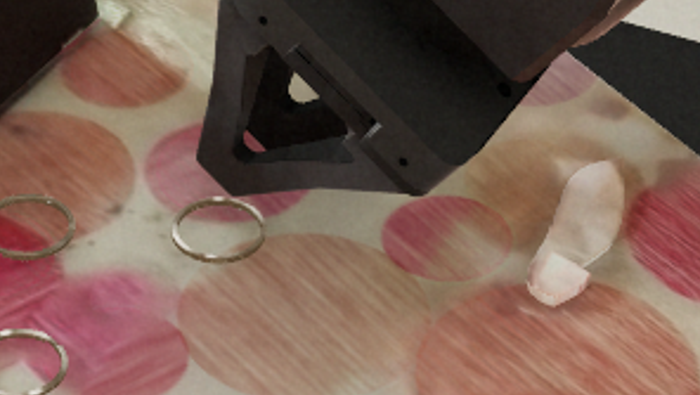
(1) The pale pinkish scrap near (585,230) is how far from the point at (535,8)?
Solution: 14.6 centimeters.
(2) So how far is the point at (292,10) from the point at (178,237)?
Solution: 13.1 centimeters.
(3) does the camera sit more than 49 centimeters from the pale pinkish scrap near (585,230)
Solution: Yes.
